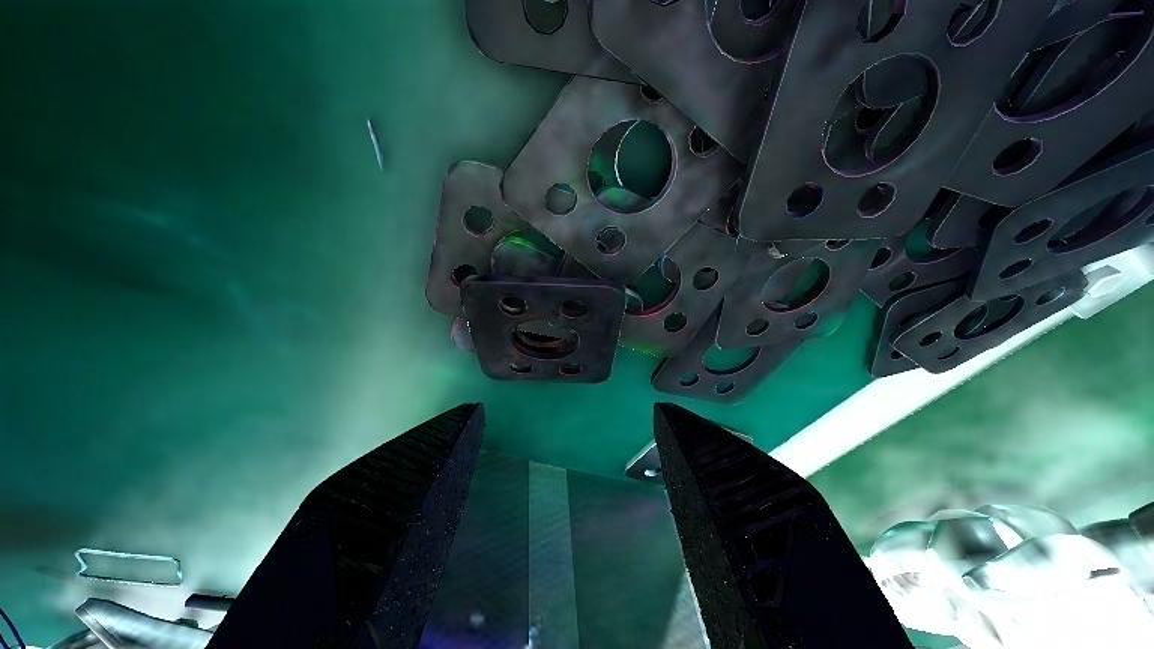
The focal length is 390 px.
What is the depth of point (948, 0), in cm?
7.4
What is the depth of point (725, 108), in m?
0.091
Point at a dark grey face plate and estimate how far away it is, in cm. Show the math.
Location: (690, 181)
Endpoints: (540, 119), (686, 229)
Span in the image = sqrt((686 - 540)**2 + (229 - 119)**2) = 183 px
Actual span ~ 5.1 cm
Distance = focal length * actual span / span in the image = 390 * 5.1 / 183 = 10.9 cm
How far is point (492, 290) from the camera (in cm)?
11.7
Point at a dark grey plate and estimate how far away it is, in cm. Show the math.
Location: (592, 322)
Endpoints: (469, 326), (620, 332)
Span in the image = sqrt((620 - 469)**2 + (332 - 326)**2) = 151 px
Actual span ~ 5.1 cm
Distance = focal length * actual span / span in the image = 390 * 5.1 / 151 = 13.2 cm
